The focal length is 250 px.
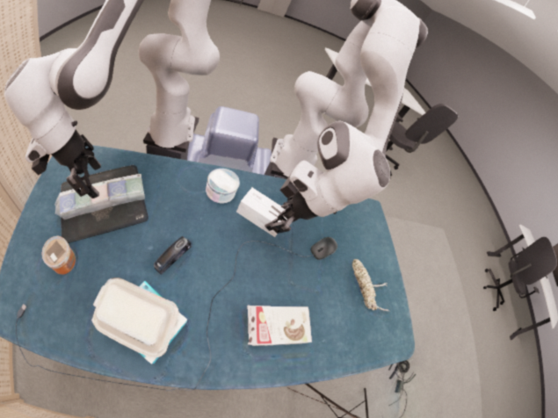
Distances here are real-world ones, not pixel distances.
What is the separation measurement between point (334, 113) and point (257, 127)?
1.368 feet

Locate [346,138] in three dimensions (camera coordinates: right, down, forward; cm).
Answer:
(13.2, -13.8, 45.1)

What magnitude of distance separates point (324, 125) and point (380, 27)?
1.391 ft

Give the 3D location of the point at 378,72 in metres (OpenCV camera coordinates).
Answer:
(0.206, -0.283, 0.426)

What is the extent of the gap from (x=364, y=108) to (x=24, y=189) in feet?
5.00

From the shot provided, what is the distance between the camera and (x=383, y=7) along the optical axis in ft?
1.29

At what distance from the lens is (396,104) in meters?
0.48

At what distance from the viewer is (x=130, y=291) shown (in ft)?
1.42

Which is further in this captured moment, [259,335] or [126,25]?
[259,335]

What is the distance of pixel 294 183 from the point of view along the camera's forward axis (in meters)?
0.51

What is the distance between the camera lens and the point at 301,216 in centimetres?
55.8

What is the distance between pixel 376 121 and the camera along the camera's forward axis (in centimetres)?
52.2

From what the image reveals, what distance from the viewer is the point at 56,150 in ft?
1.05

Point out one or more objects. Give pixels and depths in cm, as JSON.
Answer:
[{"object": "white box", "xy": [256, 204], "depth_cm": 64.0}, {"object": "beige lidded food container", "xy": [120, 320], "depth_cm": 38.4}]

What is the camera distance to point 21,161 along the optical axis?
675 millimetres

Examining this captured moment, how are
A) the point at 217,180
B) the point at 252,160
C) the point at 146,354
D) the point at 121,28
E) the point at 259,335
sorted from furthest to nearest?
the point at 252,160, the point at 217,180, the point at 259,335, the point at 146,354, the point at 121,28

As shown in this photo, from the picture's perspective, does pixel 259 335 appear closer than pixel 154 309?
No

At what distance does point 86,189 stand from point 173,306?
0.32m
